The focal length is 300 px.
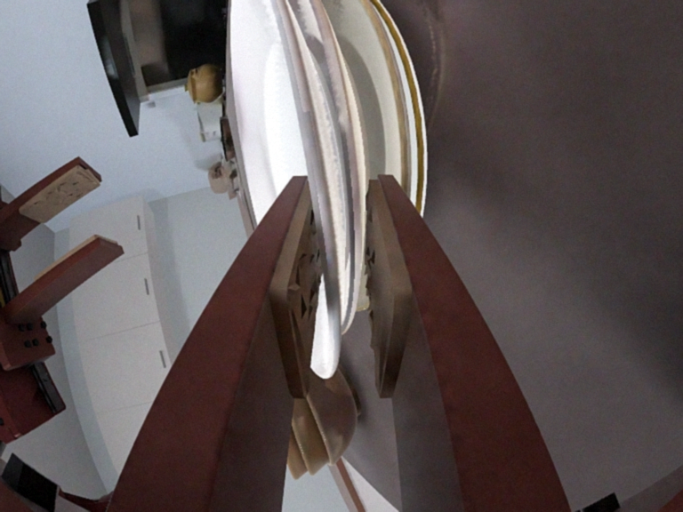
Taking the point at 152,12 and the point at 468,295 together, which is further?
the point at 152,12

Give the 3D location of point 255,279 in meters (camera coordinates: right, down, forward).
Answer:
(-0.009, 0.003, 0.032)

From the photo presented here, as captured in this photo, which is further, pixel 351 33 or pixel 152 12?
pixel 152 12

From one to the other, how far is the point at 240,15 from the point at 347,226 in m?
0.115

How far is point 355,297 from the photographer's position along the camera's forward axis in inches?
3.26

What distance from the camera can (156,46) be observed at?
98.5 centimetres

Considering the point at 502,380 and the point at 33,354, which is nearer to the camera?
the point at 502,380

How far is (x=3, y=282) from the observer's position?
0.081m

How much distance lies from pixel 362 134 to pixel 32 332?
171mm

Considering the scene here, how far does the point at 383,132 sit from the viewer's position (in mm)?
102

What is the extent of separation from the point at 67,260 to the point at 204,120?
6.148 feet

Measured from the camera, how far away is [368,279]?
6.3cm

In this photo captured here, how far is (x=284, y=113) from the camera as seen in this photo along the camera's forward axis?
111 millimetres

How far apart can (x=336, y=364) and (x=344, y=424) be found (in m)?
0.188

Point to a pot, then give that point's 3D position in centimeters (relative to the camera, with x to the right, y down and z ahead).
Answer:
(201, 84), at (-65.7, -80.4, 114.0)

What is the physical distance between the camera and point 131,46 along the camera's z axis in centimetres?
90.9

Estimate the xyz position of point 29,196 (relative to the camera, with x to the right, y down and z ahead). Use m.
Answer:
(-0.134, -0.026, 0.077)

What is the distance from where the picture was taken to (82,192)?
101 millimetres
